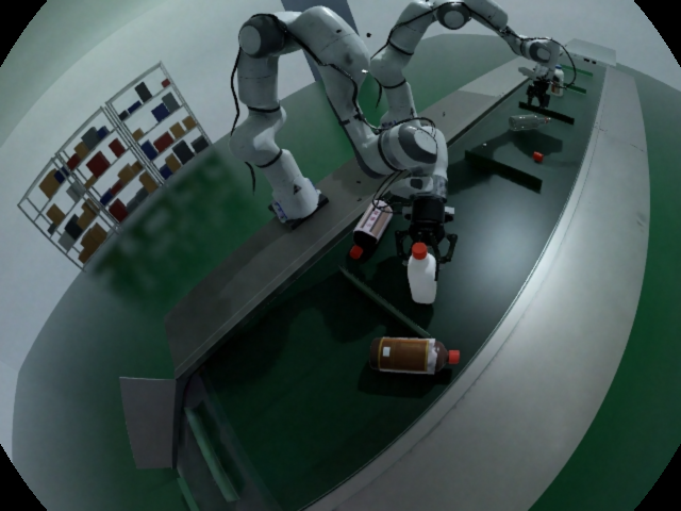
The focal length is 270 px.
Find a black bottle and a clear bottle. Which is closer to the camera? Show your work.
Black bottle: at (370, 219), depth ≈ 74.6 cm
Clear bottle: at (513, 122), depth ≈ 90.3 cm
Compare the depths: 74.6 < 90.3
Closer to the camera: black bottle
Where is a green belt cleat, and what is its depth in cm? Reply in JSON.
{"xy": [349, 276], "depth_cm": 71.9}
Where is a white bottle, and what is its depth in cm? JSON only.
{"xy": [420, 287], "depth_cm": 54.5}
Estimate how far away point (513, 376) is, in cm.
42.9
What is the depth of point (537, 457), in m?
0.31
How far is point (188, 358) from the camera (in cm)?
70.2
